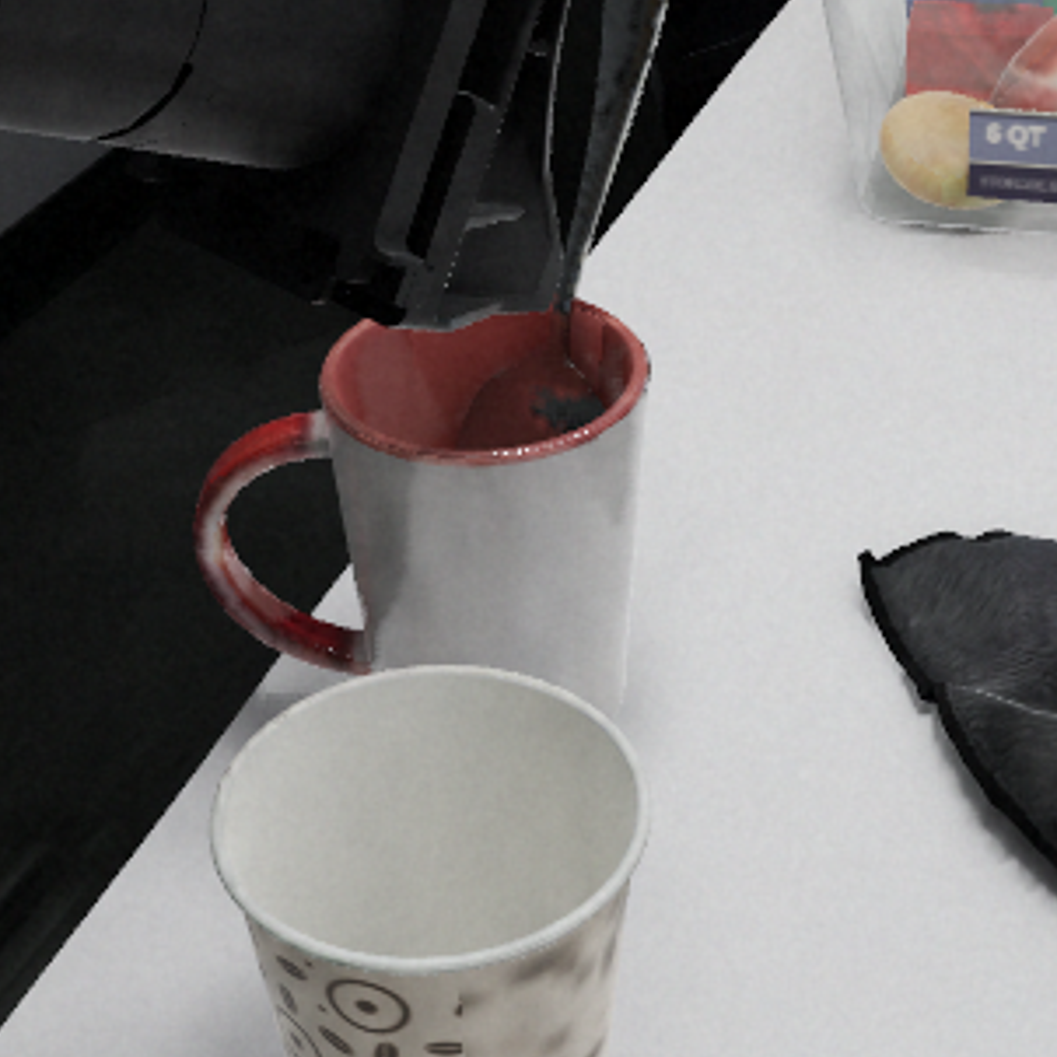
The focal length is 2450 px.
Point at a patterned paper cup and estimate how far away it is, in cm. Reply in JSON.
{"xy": [376, 803], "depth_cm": 53.3}
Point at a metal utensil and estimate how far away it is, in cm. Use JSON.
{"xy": [561, 397], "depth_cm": 67.4}
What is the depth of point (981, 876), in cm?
62.1
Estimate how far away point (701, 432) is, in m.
0.809
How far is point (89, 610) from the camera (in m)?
2.006
